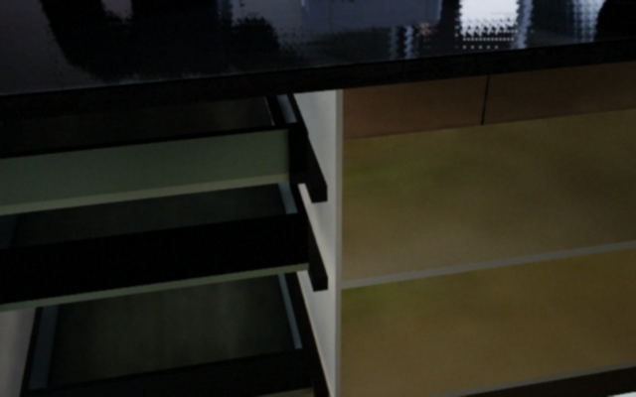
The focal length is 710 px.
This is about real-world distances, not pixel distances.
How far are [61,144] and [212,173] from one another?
303 mm

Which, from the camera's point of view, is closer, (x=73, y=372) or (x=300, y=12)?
(x=300, y=12)

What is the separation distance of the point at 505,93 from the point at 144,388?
41.04 inches

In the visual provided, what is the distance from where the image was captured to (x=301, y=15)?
1166 mm

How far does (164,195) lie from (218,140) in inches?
4.88

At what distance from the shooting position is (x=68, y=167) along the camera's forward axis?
1.037m

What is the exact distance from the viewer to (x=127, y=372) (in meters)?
1.461

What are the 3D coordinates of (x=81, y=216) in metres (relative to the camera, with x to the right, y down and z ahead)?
(-0.454, 0.035, 1.369)

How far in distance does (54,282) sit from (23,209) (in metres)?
0.157

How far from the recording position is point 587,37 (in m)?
1.072

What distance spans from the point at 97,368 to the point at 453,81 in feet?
3.295

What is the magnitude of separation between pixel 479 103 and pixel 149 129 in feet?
2.682

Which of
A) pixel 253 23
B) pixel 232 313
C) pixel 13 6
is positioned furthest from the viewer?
pixel 232 313

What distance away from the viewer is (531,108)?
1.727m

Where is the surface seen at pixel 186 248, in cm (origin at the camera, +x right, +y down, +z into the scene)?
(-21.8, 8.3, 117.6)

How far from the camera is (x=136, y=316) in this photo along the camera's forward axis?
1600mm

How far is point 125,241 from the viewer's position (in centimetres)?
114.5

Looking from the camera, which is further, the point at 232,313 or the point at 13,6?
the point at 232,313

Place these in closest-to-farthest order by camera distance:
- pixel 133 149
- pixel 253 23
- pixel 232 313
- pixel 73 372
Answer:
1. pixel 133 149
2. pixel 253 23
3. pixel 73 372
4. pixel 232 313

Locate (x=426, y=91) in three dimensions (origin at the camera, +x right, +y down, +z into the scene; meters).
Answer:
(0.252, -0.247, 1.645)

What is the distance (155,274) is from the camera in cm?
119.3

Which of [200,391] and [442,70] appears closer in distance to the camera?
[442,70]

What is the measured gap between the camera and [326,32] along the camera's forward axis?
1.101 metres
